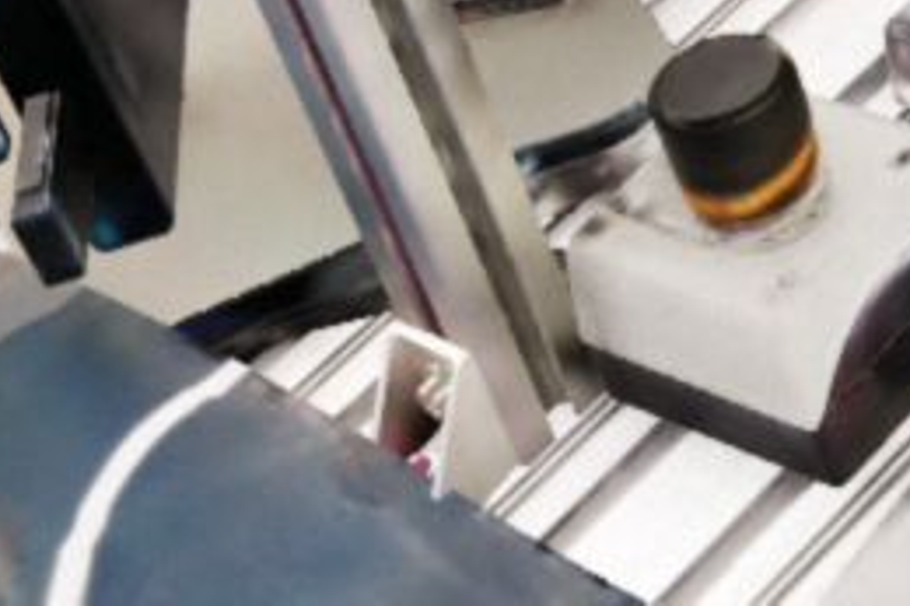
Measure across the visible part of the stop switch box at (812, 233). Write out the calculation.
True span ≈ 8.6 cm
Edges: (706, 437), (876, 112)
Apparent span = √((876 - 706)² + (437 - 112)²) = 367 px
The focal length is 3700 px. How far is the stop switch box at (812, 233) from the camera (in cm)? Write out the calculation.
Distance from the camera = focal length × true span / apparent span = 3700 × 8.6 / 367 = 86.7 cm
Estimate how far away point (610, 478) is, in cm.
87.7
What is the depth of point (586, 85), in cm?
97.1
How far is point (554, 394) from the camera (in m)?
0.90
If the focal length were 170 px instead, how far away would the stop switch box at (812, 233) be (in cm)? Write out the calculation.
Distance from the camera = focal length × true span / apparent span = 170 × 8.6 / 367 = 4.0 cm
